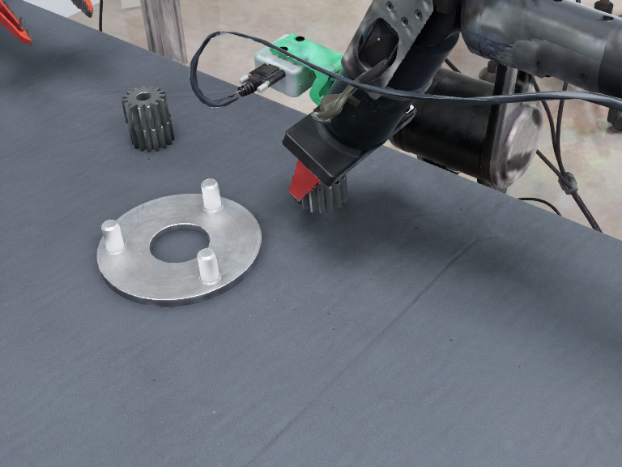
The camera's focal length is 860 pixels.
1. The spot at pixel <236, 206> — depth, in inches?
29.6
2. In this image, which is closer: the spot at pixel <299, 366> or the planetary gear @ <143, 113>?
spot at pixel <299, 366>
3. how far between the silver carrier disc @ <171, 283> and the planetary gear @ <143, 113>
Use inches.
8.3
4. Measure the spot at pixel <396, 316> to the spot at pixel <366, 39>, straight line. Use inches.
8.5
5. Figure out whether the silver carrier disc @ <171, 283> or the spot at pixel <492, 32> is nearer the camera.
spot at pixel <492, 32>
6. If I'm looking through this camera, how far away is the spot at pixel <513, 306>, in inches?
25.7
7. Please tell me whether the spot at pixel <366, 39> or the spot at pixel <543, 157> is farther from the camera.
spot at pixel <543, 157>
8. Estimate depth: the spot at pixel <396, 316>. Use inches.
25.6
